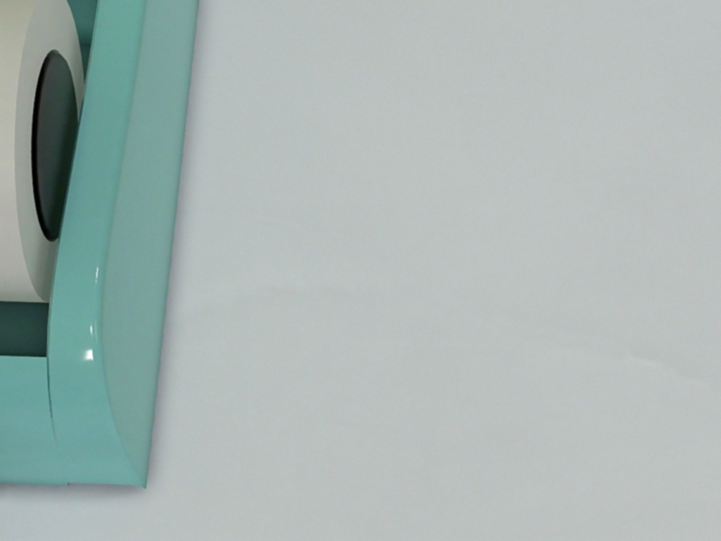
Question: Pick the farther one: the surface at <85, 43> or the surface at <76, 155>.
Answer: The surface at <85, 43>.

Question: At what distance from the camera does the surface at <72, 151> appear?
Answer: 292 millimetres.

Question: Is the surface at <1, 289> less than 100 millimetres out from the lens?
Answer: No.

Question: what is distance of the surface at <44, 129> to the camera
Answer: 268 millimetres.

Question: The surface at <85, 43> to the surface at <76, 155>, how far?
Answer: 58 millimetres.

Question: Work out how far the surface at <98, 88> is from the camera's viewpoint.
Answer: 292 millimetres.

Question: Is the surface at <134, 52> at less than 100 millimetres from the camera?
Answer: No.

